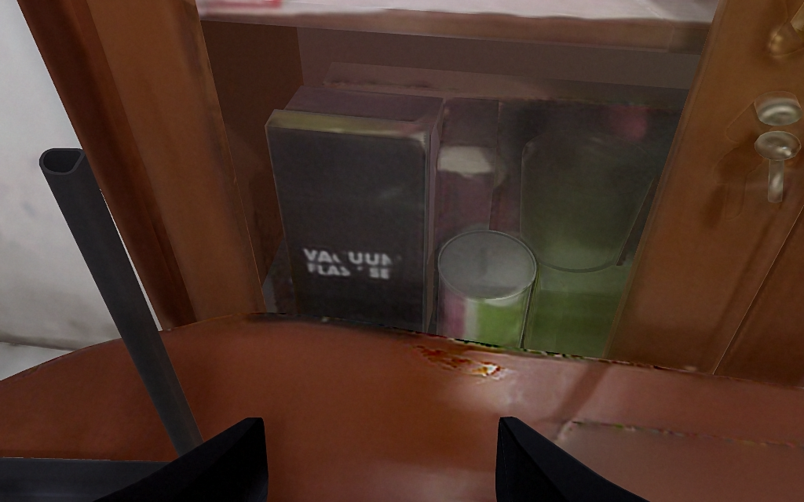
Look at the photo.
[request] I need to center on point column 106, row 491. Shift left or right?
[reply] left
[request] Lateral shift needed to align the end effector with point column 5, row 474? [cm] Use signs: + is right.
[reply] -21.2
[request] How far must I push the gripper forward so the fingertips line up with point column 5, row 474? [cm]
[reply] 20.7
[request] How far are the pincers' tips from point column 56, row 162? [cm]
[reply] 15.7
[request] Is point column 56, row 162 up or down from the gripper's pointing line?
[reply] up
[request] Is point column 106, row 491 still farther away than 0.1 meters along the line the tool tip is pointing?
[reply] yep
